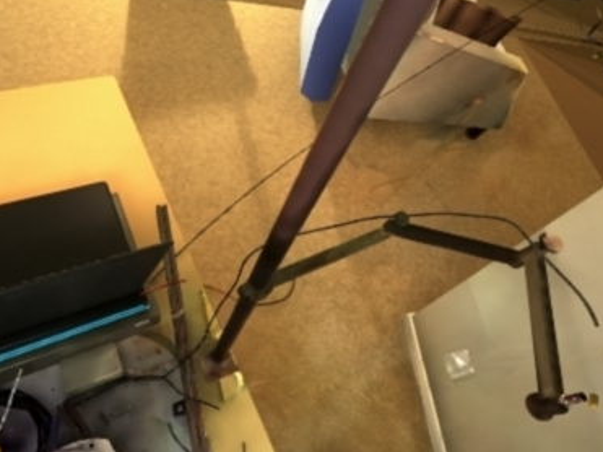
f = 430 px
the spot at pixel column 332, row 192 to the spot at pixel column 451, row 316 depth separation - 2 ft
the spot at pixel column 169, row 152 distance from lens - 7 ft
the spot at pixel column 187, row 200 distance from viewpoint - 6 ft
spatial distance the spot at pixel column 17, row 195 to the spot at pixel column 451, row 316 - 5 ft
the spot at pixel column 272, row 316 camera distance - 6 ft
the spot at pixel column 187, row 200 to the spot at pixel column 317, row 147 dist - 6 ft
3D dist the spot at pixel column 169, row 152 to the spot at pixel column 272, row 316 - 3 ft
